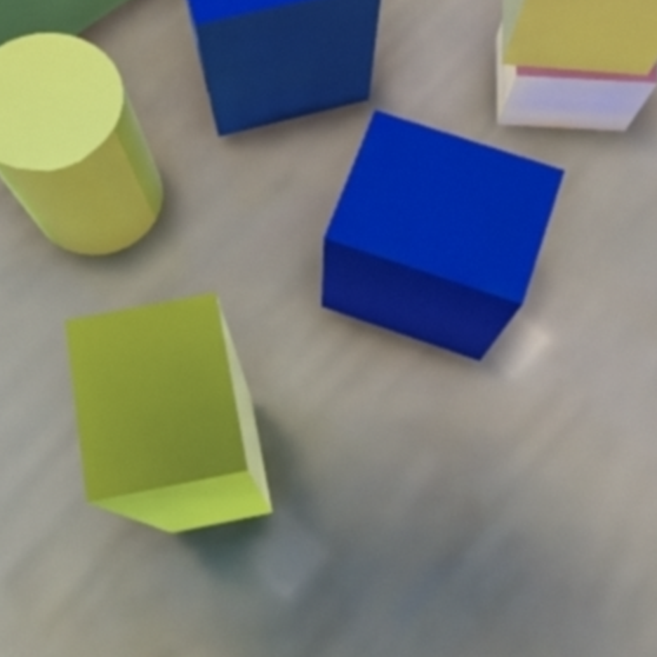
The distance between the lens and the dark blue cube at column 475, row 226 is 12.1 centimeters.
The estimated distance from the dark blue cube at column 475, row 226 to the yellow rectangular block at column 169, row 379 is 6.2 centimeters.
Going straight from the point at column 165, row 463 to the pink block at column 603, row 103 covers 12.7 centimeters.
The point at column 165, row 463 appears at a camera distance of 8.3 centimeters.
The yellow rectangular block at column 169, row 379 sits 8.7 centimeters from the camera.
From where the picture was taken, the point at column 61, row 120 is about 12.6 centimeters away.
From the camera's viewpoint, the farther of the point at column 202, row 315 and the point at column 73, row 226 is the point at column 73, row 226.
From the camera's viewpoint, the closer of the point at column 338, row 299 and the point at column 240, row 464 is the point at column 240, row 464.
